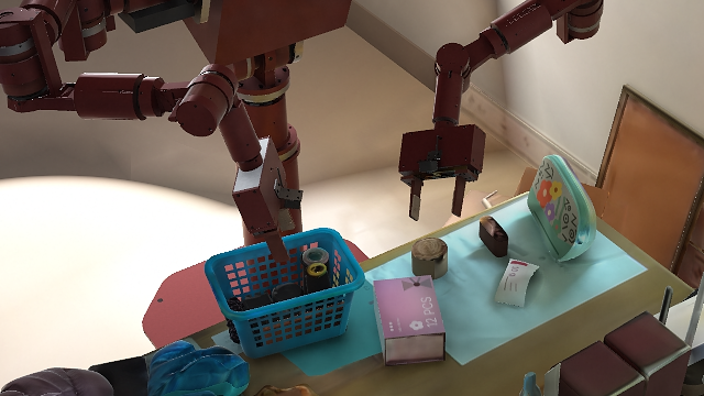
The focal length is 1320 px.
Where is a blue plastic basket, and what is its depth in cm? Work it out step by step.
Pixel: (218, 270)
Edge pixels: (221, 310), (362, 271)
Span in the image = √((362 − 221)² + (310 − 271)²) = 146 px
Physical span ≈ 24.1 cm
Distance = focal length × physical span ÷ span in the image = 1320 × 24.1 ÷ 146 = 217.9 cm
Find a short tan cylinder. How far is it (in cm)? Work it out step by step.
Pixel: (425, 261)
Edge pixels: (411, 259), (447, 259)
Span in the image = 447 − 411 = 36 px
Physical span ≈ 6.4 cm
Distance = focal length × physical span ÷ span in the image = 1320 × 6.4 ÷ 36 = 234.7 cm
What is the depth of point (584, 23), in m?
2.430
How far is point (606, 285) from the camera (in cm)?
230.5
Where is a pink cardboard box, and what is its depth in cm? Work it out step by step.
Pixel: (413, 319)
Edge pixels: (377, 323), (442, 317)
Span in the image = √((442 − 377)² + (323 − 317)²) = 65 px
Physical span ≈ 10.8 cm
Distance = focal length × physical span ÷ span in the image = 1320 × 10.8 ÷ 65 = 219.3 cm
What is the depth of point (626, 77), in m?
3.381
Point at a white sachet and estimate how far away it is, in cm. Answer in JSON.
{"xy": [516, 295], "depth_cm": 226.2}
